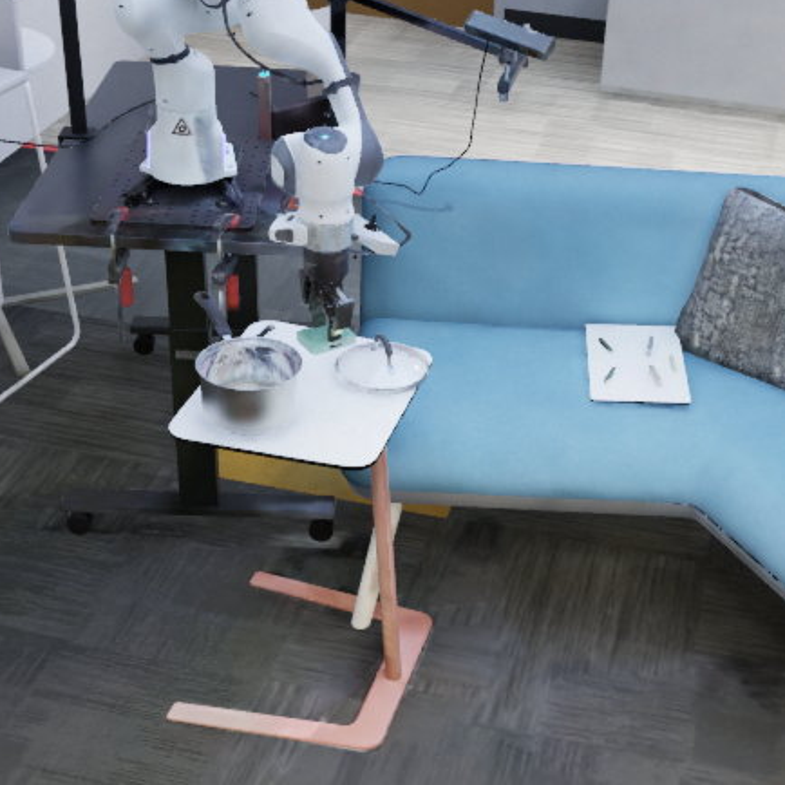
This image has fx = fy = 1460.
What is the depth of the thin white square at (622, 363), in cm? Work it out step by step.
True size: about 19.5 cm
Edges: (588, 362), (683, 365)
Apparent size = sqrt((683 - 588)^2 + (365 - 362)^2) = 95 px
Depth = focal length * true size / apparent size = 1460 * 19.5 / 95 = 299.7 cm
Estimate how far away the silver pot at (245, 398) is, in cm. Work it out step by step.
True size: about 17.5 cm
Edges: (195, 364), (301, 361)
Apparent size = sqrt((301 - 195)^2 + (364 - 361)^2) = 106 px
Depth = focal length * true size / apparent size = 1460 * 17.5 / 106 = 241.0 cm
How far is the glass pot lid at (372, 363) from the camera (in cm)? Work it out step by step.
True size: about 16.7 cm
Edges: (335, 363), (428, 363)
Apparent size = 428 - 335 = 93 px
Depth = focal length * true size / apparent size = 1460 * 16.7 / 93 = 262.2 cm
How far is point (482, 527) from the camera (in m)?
3.263
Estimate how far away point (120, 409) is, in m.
3.590
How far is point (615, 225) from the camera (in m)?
3.043
